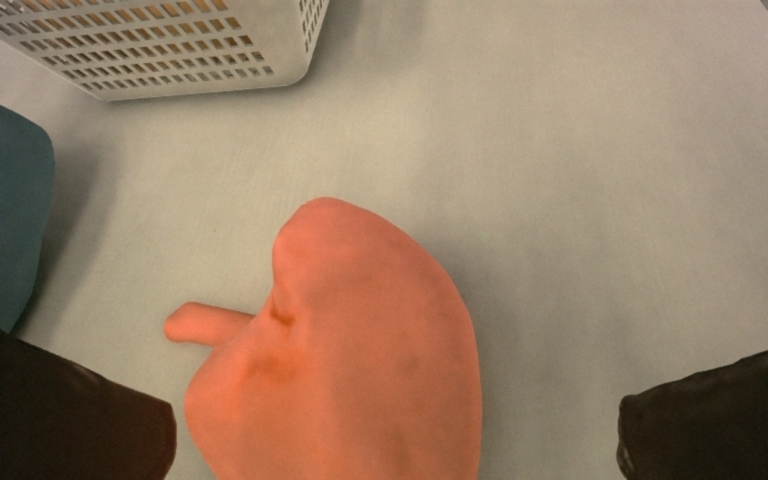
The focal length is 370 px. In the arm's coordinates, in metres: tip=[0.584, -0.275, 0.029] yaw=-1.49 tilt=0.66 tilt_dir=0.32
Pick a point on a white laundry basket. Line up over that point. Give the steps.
White laundry basket: at (285, 28)
Going straight down, the gripper lands at: (419, 409)
Offset right in the picture ≈ -0.073 m
Offset up in the picture ≈ 0.217 m
Picture right, in the arm's axes = (cos(yaw), sin(yaw)) = (cos(-1.49), sin(-1.49)) = (0.081, -0.997)
Picture up, in the arm's axes = (-sin(yaw), cos(yaw)) = (0.997, 0.081)
Move = offset right * picture right + offset up * picture up = -0.073 * (0.081, -0.997) + 0.217 * (0.997, 0.081) = (0.210, 0.090) m
New position = tip + move = (0.584, -0.275) + (0.210, 0.090) = (0.794, -0.185) m
Length of the move = sqrt(0.210^2 + 0.090^2) = 0.228 m
Lined up to begin with (within 0.02 m)? 0.228 >= 0.02, so no
